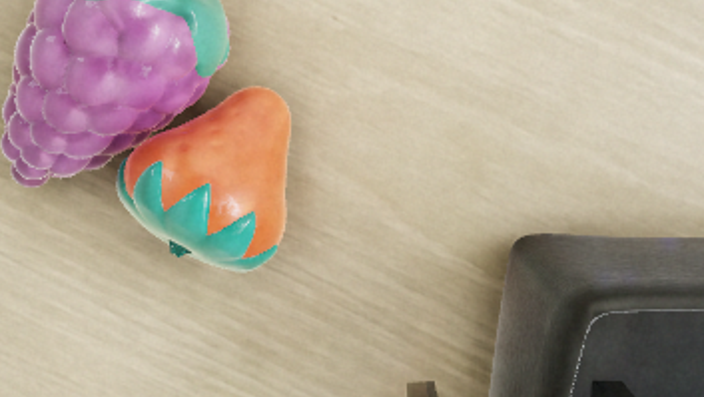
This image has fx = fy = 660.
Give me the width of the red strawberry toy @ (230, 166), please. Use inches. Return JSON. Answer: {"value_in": 1.6}
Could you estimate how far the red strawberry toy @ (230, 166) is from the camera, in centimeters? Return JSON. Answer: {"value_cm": 16.2}
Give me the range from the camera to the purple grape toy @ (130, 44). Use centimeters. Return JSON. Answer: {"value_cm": 15.1}
